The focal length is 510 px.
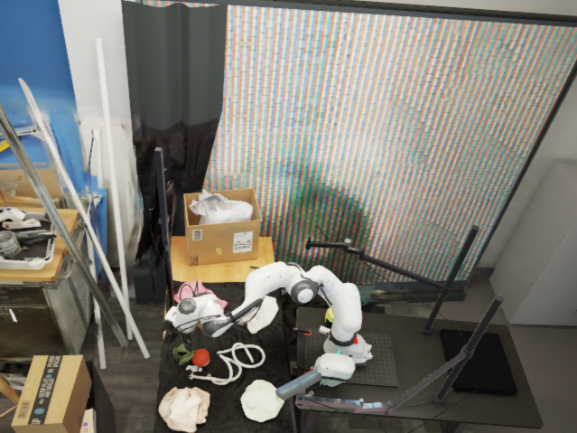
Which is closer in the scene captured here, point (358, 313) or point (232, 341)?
point (358, 313)

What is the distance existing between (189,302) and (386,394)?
1.12m

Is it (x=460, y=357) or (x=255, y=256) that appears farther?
(x=255, y=256)

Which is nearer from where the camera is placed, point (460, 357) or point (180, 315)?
point (180, 315)

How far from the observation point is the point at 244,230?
2.72 meters

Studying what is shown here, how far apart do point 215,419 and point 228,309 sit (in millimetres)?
587

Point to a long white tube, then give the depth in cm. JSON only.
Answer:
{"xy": [123, 264], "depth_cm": 308.7}

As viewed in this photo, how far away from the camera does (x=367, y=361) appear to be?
2578mm

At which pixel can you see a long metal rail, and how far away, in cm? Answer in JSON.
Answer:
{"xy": [82, 267], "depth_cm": 275.2}

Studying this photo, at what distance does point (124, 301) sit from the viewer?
125.04 inches

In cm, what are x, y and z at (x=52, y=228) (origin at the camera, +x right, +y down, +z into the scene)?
(-123.2, 6.2, 266.2)

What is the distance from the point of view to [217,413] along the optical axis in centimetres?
221.1

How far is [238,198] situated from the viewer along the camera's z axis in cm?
290.9

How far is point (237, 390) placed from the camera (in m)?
2.30

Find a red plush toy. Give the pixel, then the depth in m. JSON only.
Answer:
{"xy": [203, 354], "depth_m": 2.341}

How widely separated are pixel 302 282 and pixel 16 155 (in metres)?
1.33

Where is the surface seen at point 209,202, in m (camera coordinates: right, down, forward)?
(-0.420, -0.076, 2.688)

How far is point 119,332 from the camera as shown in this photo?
3.26 m

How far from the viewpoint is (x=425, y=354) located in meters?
2.67

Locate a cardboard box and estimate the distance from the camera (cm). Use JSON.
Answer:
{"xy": [52, 402], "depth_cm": 224.3}

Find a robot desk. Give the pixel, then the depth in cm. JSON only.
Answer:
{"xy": [404, 352], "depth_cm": 266.1}

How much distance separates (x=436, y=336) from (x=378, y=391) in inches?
19.87

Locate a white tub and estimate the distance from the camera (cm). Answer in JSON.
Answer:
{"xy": [30, 252], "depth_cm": 257.5}
